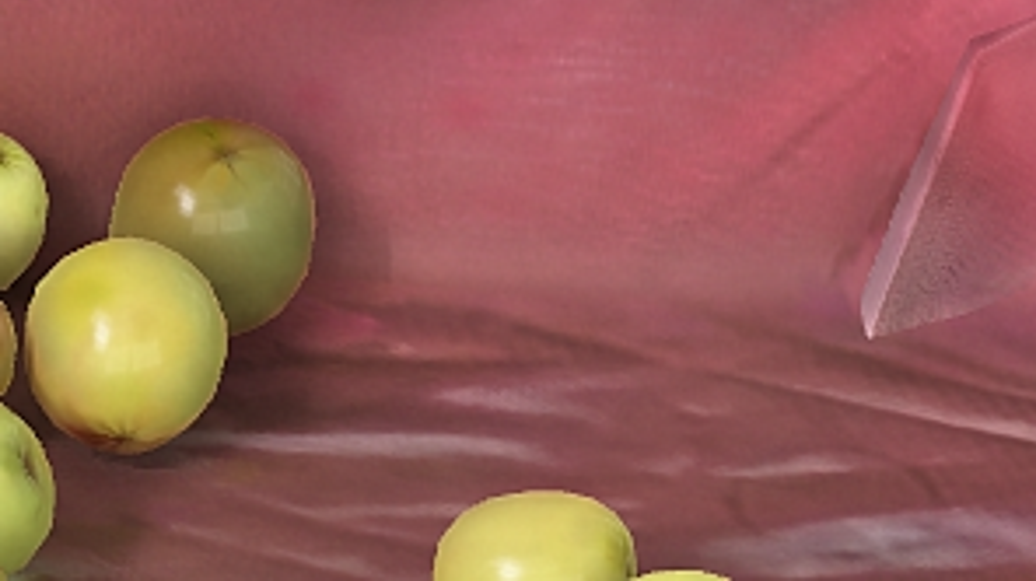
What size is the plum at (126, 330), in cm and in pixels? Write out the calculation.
Actual span ≈ 4.0 cm
Endpoints: (126, 238), (126, 454)
Apparent span = 454 - 238 = 216 px
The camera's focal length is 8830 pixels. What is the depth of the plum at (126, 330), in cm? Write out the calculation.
Distance from the camera = focal length × actual span / apparent span = 8830 × 4.0 / 216 = 163.5 cm
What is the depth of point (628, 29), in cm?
169.4
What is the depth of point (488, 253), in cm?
171.3
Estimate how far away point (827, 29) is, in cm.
169.6
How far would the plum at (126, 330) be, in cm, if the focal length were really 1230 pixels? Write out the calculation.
Distance from the camera = focal length × actual span / apparent span = 1230 × 4.0 / 216 = 22.8 cm
